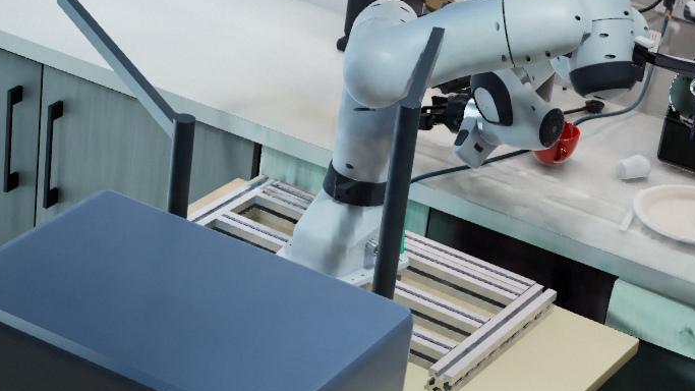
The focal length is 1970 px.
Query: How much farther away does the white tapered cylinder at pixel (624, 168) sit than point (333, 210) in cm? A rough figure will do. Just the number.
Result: 55
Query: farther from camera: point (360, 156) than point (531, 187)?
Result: No
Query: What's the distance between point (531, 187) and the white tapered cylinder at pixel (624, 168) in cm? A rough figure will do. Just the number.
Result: 18
